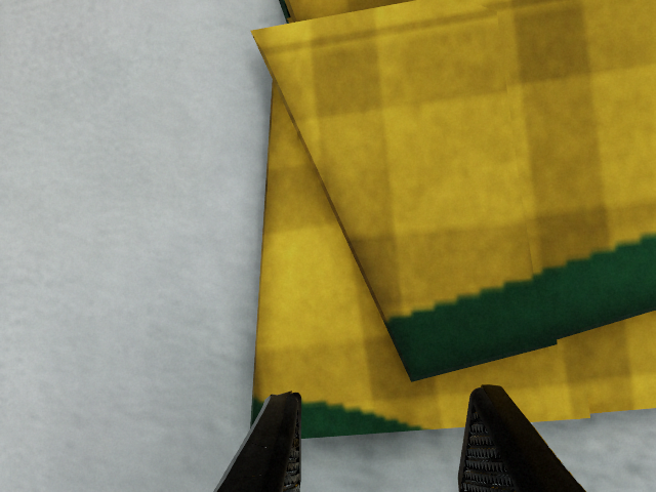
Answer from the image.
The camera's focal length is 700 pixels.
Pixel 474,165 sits 14 cm from the camera.
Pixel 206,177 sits 17 cm from the camera.
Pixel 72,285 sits 18 cm from the camera.
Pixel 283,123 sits 16 cm from the camera.
